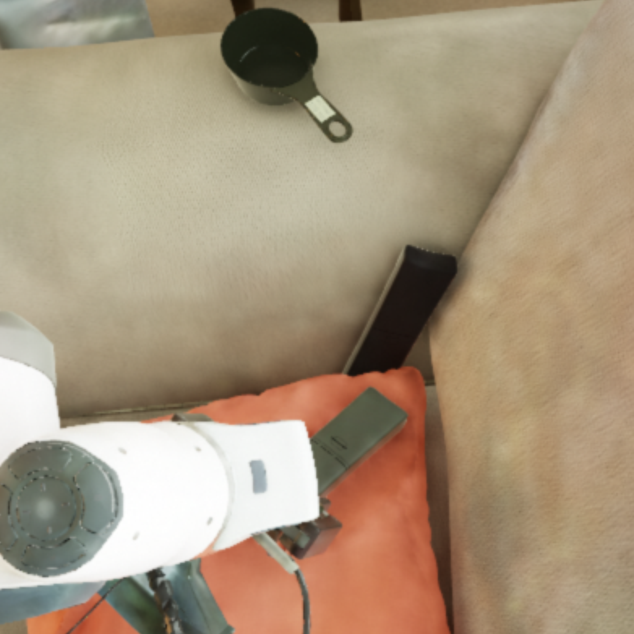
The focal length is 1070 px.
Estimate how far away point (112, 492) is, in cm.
53.6
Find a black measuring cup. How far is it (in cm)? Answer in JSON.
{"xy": [278, 73], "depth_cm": 96.6}
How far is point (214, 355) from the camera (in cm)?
105.6
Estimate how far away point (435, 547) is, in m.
0.993
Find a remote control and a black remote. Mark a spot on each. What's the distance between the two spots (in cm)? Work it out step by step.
Remote control: pixel (375, 425), depth ≈ 93.7 cm
Black remote: pixel (425, 289), depth ≈ 94.6 cm
Offset in the image plane ≈ 12.8 cm
Depth offset = 94.6 - 93.7 = 0.9 cm
Distance = sqrt(offset in the image plane^2 + depth offset^2) = sqrt(12.8^2 + 0.9^2) = 12.8 cm
